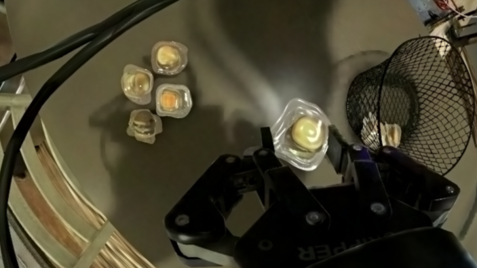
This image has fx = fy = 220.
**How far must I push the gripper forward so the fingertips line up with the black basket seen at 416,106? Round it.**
14 cm

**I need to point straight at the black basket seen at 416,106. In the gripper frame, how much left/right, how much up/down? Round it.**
right 24 cm and down 2 cm

